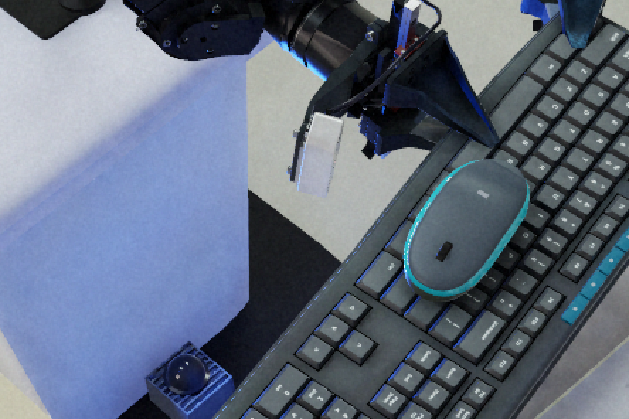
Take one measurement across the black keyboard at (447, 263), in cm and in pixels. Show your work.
True size ≈ 15.0 cm
Edge pixels: (381, 212), (563, 353)
Apparent size = √((563 − 381)² + (353 − 212)²) = 230 px
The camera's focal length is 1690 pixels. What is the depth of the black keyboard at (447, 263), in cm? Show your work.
Depth = focal length × true size / apparent size = 1690 × 15.0 / 230 = 110.2 cm
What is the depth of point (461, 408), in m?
1.038
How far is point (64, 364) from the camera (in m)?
1.773
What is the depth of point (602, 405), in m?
1.112
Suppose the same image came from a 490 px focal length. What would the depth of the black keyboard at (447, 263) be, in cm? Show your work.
Depth = focal length × true size / apparent size = 490 × 15.0 / 230 = 32.0 cm
